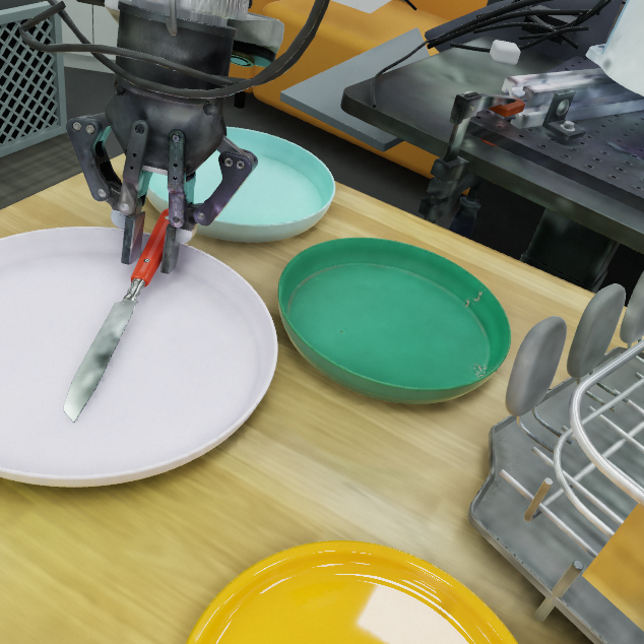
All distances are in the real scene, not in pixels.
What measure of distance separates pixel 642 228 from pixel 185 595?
53.2 cm

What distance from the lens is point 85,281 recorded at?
1.740ft

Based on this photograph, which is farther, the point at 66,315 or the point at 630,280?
the point at 630,280

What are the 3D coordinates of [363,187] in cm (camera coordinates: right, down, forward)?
(13.1, -43.0, 227.7)

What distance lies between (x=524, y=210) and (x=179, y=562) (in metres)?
1.094

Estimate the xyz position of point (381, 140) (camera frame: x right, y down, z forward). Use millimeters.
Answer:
(77, -235, 923)

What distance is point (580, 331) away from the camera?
1.287 ft

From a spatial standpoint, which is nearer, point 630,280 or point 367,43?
point 630,280

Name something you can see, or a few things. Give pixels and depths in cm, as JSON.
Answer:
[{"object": "knife", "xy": [115, 325], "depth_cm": 48.2}, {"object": "green plate", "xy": [403, 303], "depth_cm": 58.4}]

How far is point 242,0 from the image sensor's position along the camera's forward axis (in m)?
0.456

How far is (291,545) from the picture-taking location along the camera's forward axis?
1.285 feet

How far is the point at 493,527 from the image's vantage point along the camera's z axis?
1.318 ft

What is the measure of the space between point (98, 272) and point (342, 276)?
19.7 centimetres

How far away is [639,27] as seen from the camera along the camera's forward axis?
0.718 metres

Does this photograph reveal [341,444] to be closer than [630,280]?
Yes

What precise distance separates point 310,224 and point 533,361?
318 mm

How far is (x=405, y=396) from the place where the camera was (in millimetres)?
480

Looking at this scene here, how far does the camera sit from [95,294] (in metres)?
0.522
